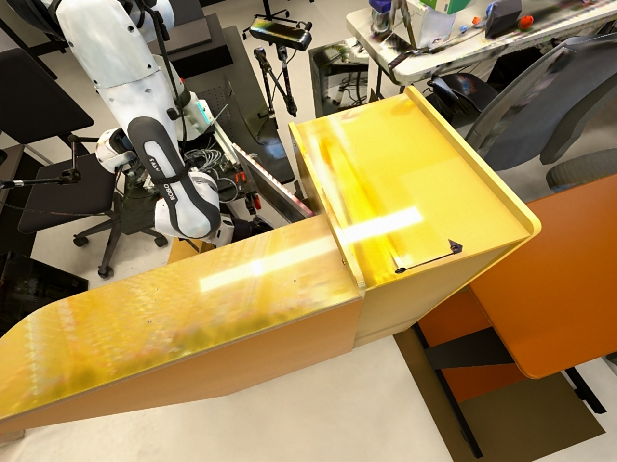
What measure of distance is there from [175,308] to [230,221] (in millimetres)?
303

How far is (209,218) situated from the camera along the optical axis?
1.783 ft

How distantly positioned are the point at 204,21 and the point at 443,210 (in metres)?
1.531

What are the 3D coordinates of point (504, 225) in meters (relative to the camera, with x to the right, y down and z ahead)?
(0.299, -0.008, 0.399)

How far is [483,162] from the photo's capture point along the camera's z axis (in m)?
0.439

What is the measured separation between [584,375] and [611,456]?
0.266 meters

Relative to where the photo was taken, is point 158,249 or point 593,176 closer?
point 593,176

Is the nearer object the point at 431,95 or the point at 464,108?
the point at 464,108

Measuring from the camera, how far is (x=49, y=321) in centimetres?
43.7

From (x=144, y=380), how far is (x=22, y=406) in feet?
0.507

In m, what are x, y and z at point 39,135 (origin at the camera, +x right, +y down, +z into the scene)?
(-1.400, -0.499, 1.363)

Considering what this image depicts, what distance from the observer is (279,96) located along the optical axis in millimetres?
2294

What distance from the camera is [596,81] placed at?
0.784m

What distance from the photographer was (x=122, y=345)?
0.402 meters

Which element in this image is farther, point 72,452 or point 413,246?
point 72,452

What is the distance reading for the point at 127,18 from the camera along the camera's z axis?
394 mm

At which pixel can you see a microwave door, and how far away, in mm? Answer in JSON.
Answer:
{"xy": [289, 206], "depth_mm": 557}

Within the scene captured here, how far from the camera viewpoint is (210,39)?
121.3 cm
